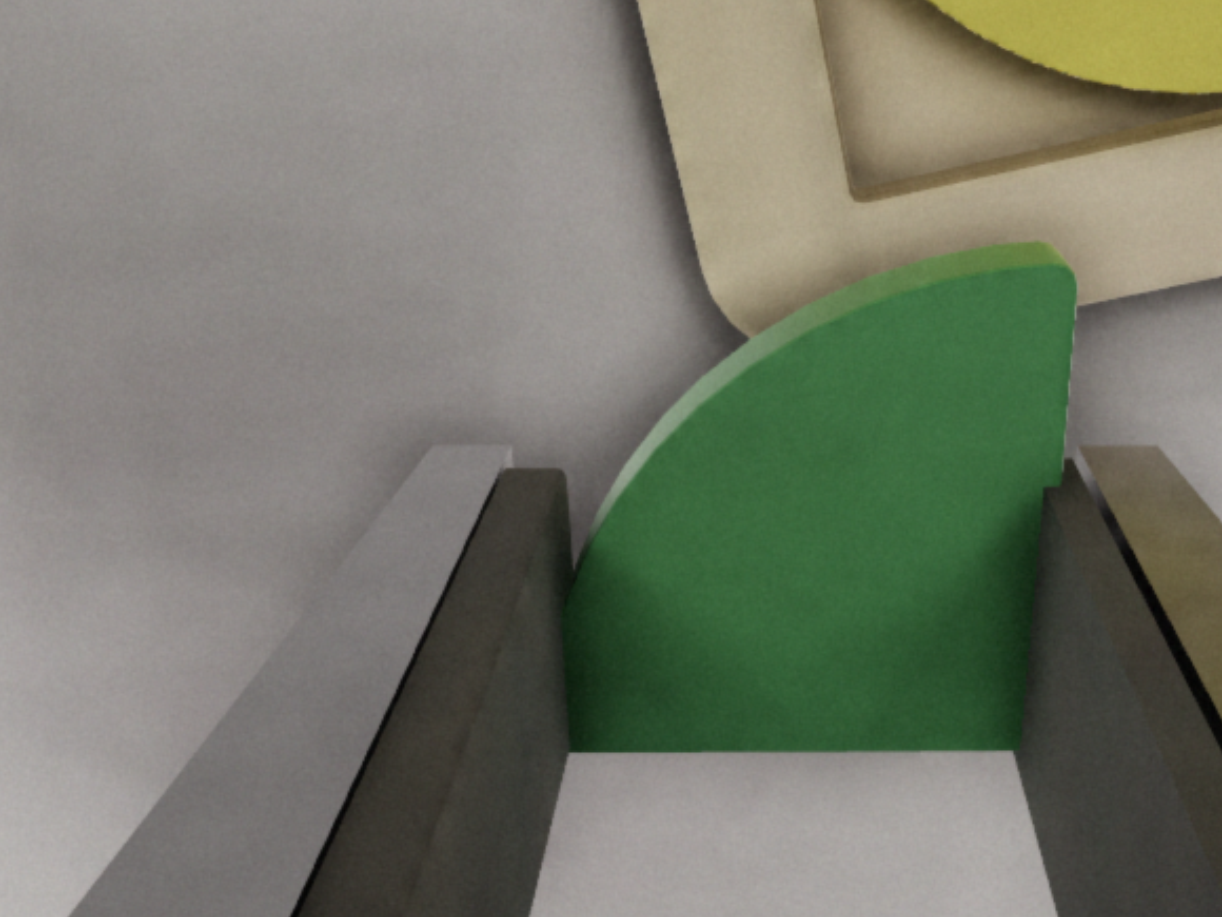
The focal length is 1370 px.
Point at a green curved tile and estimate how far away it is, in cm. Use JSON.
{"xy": [778, 481], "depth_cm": 6.5}
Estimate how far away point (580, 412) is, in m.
0.09
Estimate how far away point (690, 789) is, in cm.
10.6
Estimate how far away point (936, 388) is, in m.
0.06
